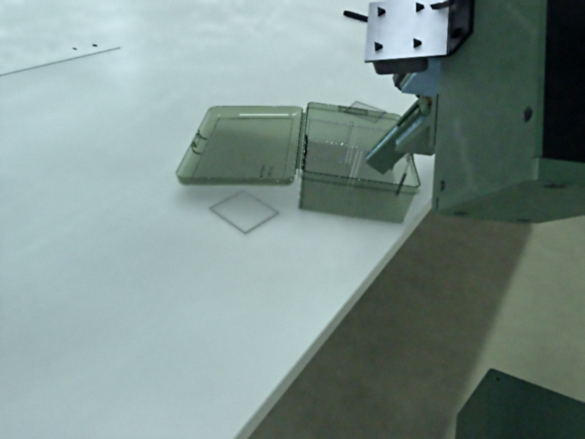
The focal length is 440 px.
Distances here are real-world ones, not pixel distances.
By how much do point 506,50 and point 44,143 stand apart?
491 mm

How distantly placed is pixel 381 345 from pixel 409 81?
1.084m

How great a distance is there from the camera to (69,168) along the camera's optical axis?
0.455 metres

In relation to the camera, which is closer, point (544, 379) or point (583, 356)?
point (544, 379)

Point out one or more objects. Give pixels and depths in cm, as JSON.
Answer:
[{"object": "clear plastic sheet", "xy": [244, 216], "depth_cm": 42.4}, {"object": "clear grey-green hinged box", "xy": [263, 149], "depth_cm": 47.7}]

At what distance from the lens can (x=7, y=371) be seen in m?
0.278

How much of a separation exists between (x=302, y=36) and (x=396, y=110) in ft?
1.152

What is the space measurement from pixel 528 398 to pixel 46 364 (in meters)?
0.905

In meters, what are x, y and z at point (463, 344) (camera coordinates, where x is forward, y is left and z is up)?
(1.279, -0.500, -0.366)

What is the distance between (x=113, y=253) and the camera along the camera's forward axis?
1.209 ft

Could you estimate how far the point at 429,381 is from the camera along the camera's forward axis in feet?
3.840

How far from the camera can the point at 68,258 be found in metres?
0.358

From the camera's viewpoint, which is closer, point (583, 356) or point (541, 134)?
point (541, 134)

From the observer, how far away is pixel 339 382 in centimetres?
113.7

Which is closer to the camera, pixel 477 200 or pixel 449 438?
pixel 477 200

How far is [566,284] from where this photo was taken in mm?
1538

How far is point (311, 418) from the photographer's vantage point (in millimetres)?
1052

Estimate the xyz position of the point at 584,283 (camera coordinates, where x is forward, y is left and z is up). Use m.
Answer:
(1.556, -1.038, -0.226)
